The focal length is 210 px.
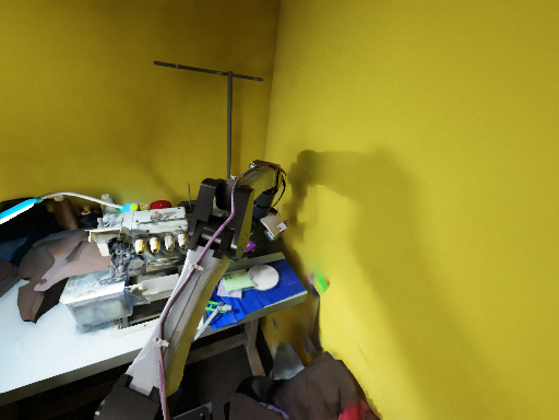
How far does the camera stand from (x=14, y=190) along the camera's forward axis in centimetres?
65.5

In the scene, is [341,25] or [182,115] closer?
[341,25]

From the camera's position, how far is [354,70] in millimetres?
457

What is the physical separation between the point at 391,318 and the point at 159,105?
0.878 m

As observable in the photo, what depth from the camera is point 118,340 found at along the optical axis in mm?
468

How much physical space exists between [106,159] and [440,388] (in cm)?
103.4

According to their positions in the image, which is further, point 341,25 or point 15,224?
point 15,224

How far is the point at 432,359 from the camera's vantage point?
372mm

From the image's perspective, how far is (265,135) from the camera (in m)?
0.900

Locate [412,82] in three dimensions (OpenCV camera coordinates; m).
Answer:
(0.219, -0.210, 0.353)

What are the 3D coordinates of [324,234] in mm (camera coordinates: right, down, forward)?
(130, 70, 614)

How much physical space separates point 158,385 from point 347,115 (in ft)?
1.890

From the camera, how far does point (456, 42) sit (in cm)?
29.5

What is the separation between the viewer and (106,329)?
19.03 inches

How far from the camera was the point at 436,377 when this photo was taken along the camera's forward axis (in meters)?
0.370

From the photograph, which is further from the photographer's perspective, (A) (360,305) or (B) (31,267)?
(B) (31,267)

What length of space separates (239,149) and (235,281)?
0.529 m

